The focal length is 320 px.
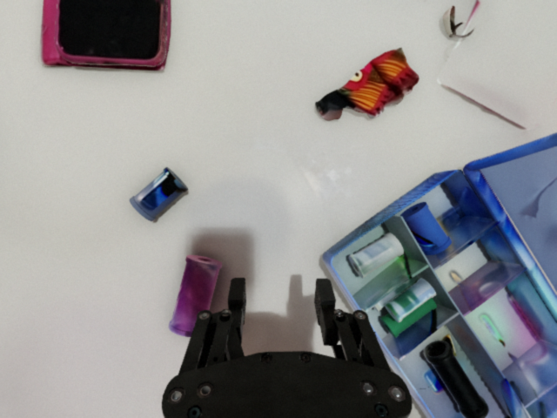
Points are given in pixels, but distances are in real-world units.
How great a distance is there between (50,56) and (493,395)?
0.43 m

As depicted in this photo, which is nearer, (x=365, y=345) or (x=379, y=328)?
(x=365, y=345)

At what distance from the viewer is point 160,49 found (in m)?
0.23

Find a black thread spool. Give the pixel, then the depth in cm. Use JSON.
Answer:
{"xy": [444, 364], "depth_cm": 23.2}

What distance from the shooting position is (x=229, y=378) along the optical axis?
120mm

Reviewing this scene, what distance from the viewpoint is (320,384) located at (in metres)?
0.12

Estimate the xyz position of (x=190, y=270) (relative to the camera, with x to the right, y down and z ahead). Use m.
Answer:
(-0.061, 0.042, 0.217)

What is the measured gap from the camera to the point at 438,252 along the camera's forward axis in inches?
9.07

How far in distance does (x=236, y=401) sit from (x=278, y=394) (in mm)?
15

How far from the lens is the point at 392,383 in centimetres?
11.9

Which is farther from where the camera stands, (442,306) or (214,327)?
(442,306)

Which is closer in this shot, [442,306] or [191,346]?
[191,346]

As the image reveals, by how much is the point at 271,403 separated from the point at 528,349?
10.03 inches

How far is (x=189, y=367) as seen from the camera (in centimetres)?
12.7

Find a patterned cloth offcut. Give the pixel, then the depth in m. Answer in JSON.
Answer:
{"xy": [387, 78], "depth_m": 0.243}

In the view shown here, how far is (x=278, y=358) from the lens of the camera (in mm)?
128

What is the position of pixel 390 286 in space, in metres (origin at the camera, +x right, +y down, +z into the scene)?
(0.077, 0.054, 0.218)

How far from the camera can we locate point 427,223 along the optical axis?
229 millimetres

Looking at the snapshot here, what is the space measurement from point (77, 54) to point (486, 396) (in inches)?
15.85
